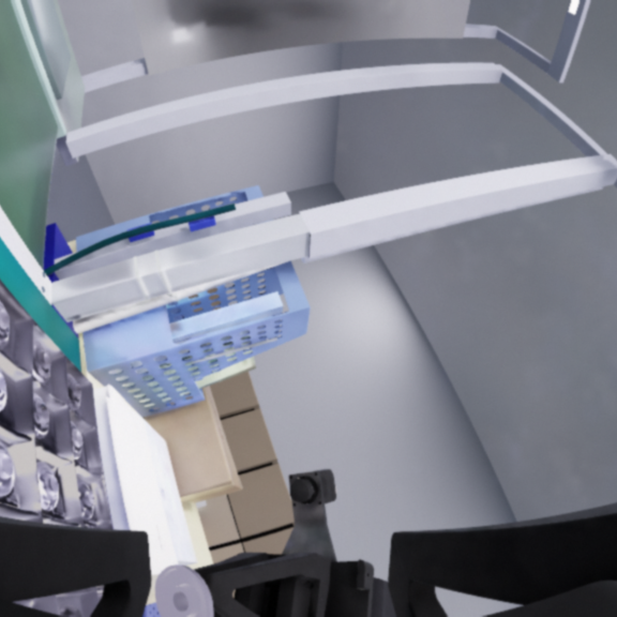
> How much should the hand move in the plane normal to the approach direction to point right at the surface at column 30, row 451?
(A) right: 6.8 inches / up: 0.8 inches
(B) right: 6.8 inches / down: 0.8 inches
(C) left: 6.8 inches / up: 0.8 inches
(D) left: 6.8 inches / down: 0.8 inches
(D)
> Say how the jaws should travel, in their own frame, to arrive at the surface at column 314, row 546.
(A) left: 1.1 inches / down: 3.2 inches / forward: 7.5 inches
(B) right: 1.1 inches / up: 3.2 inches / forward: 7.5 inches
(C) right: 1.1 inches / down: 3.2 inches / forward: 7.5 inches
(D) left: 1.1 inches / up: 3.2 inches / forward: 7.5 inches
(C)
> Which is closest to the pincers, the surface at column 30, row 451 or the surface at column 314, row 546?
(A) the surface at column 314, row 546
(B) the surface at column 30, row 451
(A)
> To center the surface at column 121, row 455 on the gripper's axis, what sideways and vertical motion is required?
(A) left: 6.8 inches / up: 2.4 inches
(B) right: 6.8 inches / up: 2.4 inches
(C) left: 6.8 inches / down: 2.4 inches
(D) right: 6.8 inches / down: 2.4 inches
(C)
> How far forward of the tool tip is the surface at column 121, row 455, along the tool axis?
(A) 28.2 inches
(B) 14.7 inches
(B)
